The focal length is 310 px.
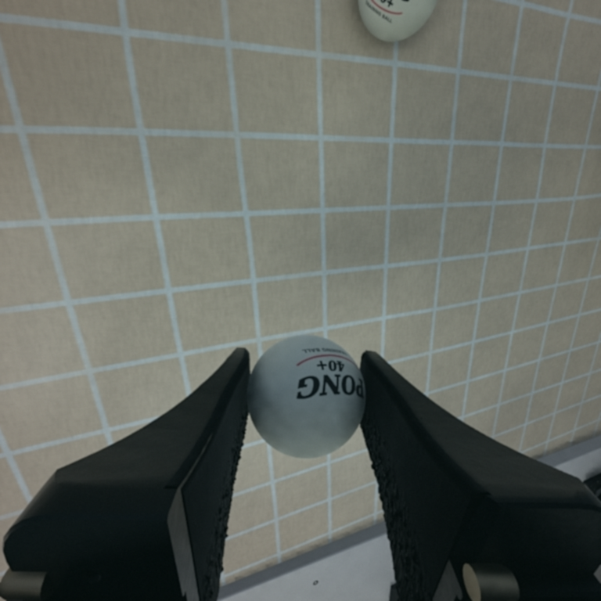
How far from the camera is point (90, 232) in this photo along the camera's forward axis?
0.155 meters

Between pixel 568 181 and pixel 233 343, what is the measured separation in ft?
1.001

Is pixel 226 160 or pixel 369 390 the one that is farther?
pixel 226 160

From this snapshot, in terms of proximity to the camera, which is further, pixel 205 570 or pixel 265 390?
pixel 265 390

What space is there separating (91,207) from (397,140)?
0.180 m

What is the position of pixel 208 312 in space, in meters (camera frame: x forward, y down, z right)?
(0.186, 0.007, -0.055)

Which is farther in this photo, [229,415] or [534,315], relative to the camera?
[534,315]

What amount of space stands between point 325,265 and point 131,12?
0.508 feet

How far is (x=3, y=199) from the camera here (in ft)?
0.460

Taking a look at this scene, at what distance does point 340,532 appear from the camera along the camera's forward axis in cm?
28.3

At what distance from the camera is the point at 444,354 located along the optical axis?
26.7 centimetres

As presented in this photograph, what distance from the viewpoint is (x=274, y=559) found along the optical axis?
263 mm

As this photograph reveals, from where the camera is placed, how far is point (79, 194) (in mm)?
149

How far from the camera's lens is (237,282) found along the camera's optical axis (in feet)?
0.615

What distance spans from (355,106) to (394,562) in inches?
8.23

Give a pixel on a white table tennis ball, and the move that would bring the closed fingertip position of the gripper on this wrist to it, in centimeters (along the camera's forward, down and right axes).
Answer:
(323, 386), offset (-2.8, -0.1, 0.5)

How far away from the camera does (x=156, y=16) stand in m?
0.141

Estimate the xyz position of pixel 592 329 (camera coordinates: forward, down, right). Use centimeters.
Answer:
(33.7, 3.2, 31.7)
